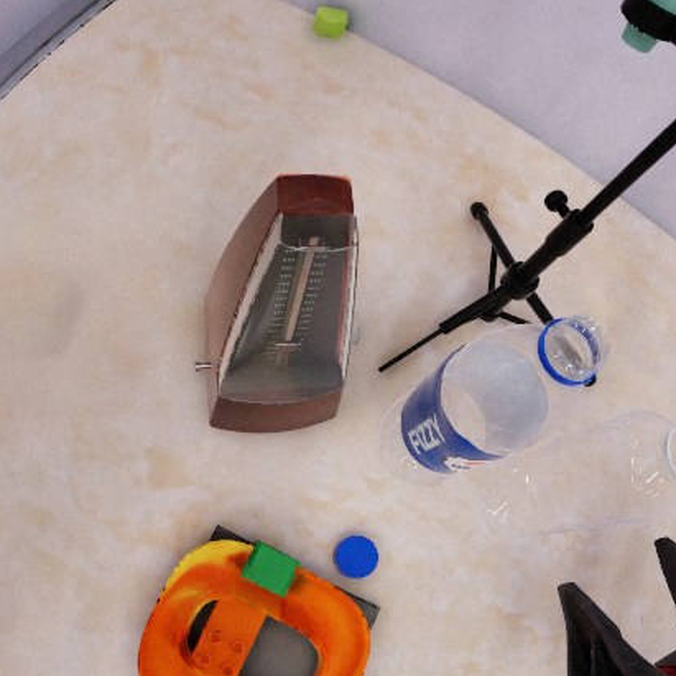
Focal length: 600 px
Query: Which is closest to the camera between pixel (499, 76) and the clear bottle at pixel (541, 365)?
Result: clear bottle at pixel (541, 365)
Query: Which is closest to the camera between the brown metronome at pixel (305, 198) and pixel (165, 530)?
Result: brown metronome at pixel (305, 198)
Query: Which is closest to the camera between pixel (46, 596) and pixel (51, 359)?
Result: pixel (46, 596)
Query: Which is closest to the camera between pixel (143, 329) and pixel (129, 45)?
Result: pixel (143, 329)
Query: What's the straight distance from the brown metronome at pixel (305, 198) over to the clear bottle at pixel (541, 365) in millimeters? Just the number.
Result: 124
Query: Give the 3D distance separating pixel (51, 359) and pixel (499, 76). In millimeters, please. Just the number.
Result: 472
